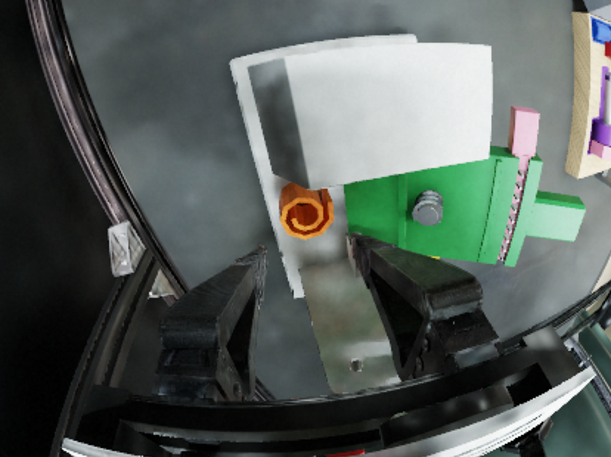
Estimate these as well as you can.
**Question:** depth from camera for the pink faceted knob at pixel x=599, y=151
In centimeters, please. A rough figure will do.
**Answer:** ~17 centimeters.

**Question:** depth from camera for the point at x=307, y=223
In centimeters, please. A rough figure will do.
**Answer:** ~18 centimeters.

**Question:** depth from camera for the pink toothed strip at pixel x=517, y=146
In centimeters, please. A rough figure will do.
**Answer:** ~11 centimeters.

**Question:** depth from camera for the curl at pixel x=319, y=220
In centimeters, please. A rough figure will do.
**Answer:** ~17 centimeters.

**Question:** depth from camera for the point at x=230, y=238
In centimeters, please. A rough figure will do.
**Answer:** ~22 centimeters.

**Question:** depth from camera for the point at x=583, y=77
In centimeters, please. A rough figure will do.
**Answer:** ~15 centimeters.

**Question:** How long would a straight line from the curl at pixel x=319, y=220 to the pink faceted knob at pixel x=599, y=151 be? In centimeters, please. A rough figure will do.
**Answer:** ~31 centimeters.

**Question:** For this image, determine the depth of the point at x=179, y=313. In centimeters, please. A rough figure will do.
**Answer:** ~8 centimeters.

